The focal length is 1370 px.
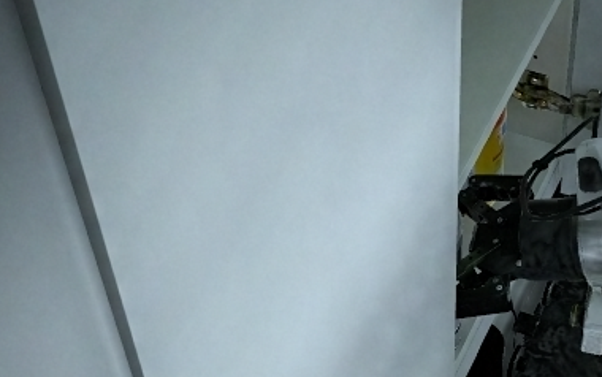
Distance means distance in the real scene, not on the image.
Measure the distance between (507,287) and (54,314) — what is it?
28.48 inches

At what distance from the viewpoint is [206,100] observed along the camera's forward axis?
2.023 feet

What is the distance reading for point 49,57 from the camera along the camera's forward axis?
0.49m

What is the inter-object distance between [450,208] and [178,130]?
0.51 meters

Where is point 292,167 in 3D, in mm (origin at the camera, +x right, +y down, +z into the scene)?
(-5, -12, 738)

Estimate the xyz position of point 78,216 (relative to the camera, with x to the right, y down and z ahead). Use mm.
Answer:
(-89, 11, 553)

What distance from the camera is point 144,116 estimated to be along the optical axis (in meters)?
0.57

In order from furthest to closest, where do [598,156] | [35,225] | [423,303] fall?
[598,156]
[423,303]
[35,225]

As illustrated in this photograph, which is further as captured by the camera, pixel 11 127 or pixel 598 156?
pixel 598 156

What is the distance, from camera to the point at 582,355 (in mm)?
1998

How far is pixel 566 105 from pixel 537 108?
0.05 metres

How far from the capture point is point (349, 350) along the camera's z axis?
37.10 inches

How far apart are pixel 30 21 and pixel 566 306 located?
167.1cm

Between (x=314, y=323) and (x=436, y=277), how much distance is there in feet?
0.90

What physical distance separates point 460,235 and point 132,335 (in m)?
0.68

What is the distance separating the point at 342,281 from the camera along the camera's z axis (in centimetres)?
88.1

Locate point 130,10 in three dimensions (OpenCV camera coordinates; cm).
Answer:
(-6.6, -6.9, 53.1)

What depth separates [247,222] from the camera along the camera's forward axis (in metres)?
0.70

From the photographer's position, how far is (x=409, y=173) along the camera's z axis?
0.95m

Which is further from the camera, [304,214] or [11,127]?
[304,214]

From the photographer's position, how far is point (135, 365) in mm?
640

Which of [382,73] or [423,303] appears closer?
[382,73]

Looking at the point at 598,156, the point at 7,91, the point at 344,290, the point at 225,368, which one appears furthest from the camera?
the point at 598,156
